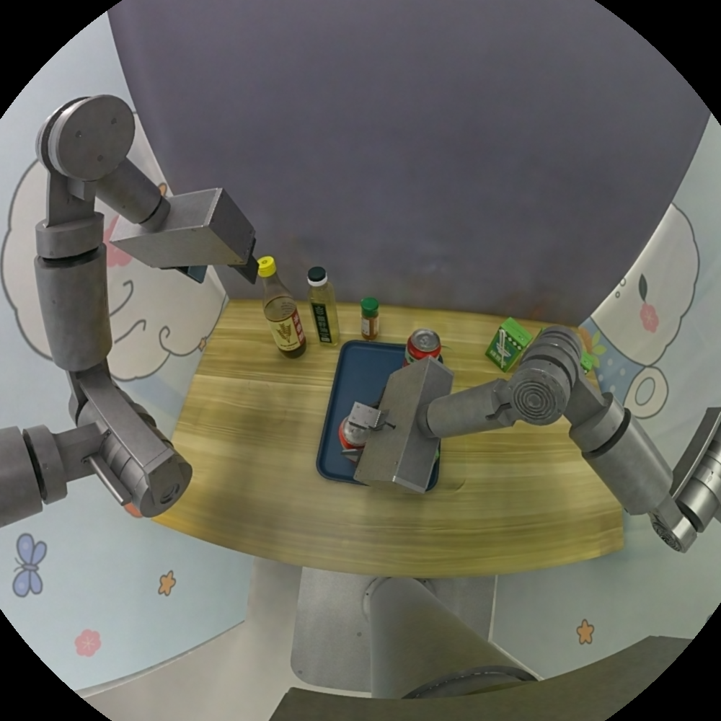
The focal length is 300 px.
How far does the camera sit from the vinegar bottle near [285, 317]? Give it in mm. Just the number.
519

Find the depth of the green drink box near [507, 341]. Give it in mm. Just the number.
544

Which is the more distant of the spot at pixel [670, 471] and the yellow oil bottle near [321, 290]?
yellow oil bottle near [321, 290]

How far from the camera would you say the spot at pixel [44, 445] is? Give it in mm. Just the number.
117

